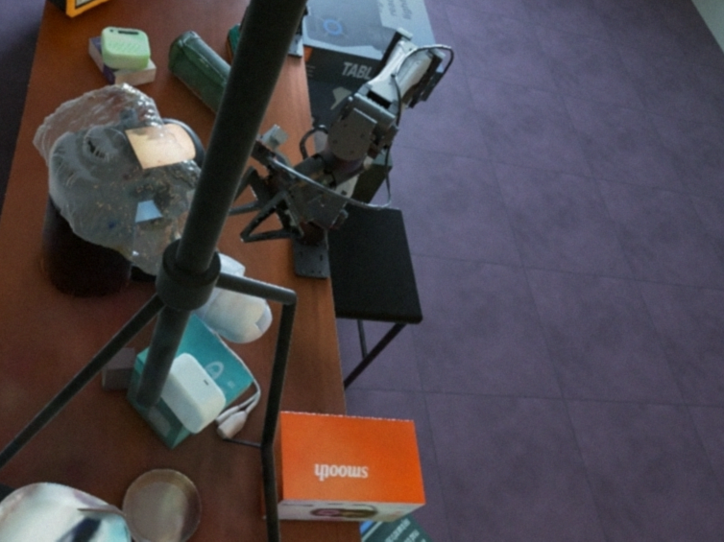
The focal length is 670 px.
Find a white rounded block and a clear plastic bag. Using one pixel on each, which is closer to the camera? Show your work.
White rounded block: at (192, 398), depth ≈ 81.0 cm
Clear plastic bag: at (138, 214), depth ≈ 93.2 cm
Compare the depths: 81.0 < 93.2
Closer to the camera: white rounded block
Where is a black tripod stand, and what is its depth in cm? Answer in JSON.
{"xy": [185, 280], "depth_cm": 59.0}
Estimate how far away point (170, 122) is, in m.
1.01
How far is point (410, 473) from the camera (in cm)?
99.3
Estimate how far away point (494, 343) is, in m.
2.62
